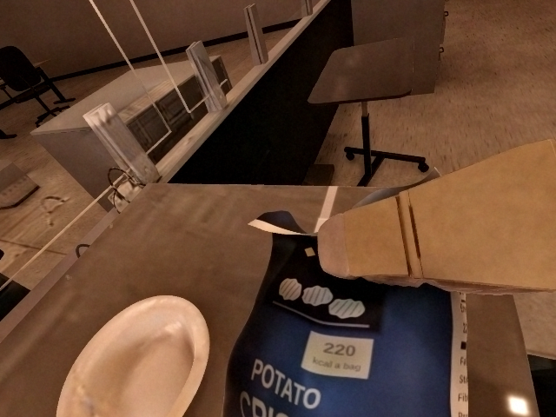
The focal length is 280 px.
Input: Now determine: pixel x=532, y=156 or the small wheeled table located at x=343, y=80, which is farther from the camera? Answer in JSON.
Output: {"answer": "small wheeled table located at x=343, y=80"}
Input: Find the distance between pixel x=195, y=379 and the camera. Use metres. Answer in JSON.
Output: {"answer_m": 0.241}
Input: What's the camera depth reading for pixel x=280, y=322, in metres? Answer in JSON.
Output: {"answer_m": 0.133}
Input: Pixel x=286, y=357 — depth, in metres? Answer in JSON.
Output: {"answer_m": 0.119}
